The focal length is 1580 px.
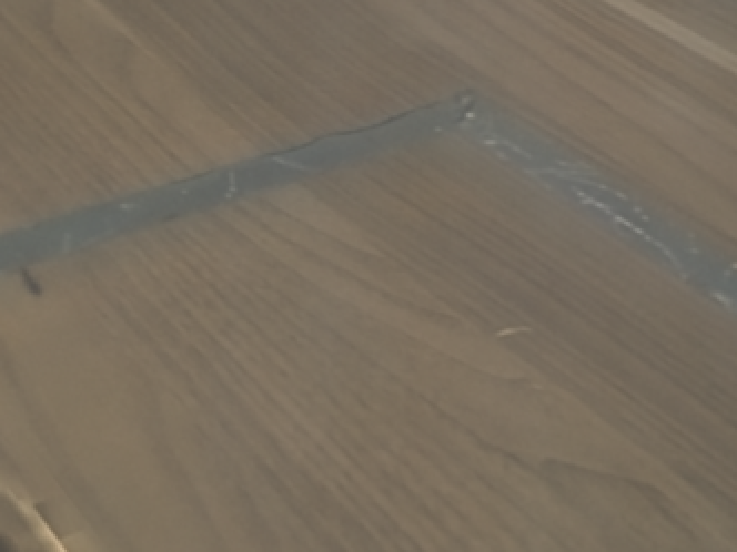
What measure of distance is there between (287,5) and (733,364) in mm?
234

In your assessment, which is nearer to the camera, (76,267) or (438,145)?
(76,267)

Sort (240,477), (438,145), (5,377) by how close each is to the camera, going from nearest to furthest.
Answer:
(240,477) < (5,377) < (438,145)

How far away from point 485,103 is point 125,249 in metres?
0.140

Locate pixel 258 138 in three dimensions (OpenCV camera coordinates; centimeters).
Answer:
(-3.4, -4.3, 49.1)

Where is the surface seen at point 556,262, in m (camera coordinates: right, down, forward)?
(0.052, -0.004, 0.443)

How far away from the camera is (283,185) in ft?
1.539

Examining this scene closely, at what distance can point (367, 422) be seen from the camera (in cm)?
38.4

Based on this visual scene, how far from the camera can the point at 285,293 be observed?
0.425 metres

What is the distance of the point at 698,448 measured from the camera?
0.382m

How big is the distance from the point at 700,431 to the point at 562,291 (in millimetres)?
62

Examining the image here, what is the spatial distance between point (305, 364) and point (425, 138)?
0.393ft

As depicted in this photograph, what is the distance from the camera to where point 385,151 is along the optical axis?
0.487m

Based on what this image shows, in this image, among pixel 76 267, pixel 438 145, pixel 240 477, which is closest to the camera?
pixel 240 477

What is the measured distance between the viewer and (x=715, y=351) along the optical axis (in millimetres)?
414

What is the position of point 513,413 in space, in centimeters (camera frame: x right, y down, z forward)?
(3.5, 3.3, 38.9)

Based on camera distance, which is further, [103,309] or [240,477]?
[103,309]

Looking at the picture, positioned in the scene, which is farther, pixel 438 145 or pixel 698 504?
pixel 438 145

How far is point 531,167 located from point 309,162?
68 mm

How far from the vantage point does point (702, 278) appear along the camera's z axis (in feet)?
1.444

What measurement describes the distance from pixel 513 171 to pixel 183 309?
120 mm

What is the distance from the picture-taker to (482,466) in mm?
373

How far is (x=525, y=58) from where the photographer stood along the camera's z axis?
21.36 inches
